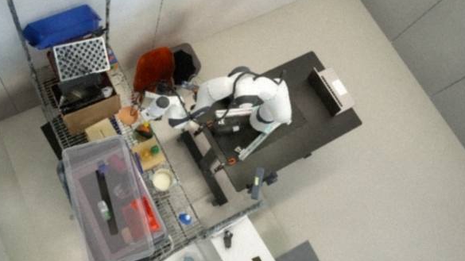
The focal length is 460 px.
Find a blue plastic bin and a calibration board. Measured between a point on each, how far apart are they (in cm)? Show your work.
Blue plastic bin: at (33, 32), depth ≈ 246.3 cm
Calibration board: at (82, 60), depth ≈ 262.5 cm
Gap in the image plane ≈ 26.7 cm
Depth gap = 262.5 − 246.3 = 16.2 cm
Total distance = √(gap in the image plane² + depth gap²) = √(26.7² + 16.2²) = 31.2 cm
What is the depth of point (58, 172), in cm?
235.8
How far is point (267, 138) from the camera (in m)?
2.869
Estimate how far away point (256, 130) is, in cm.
288.4
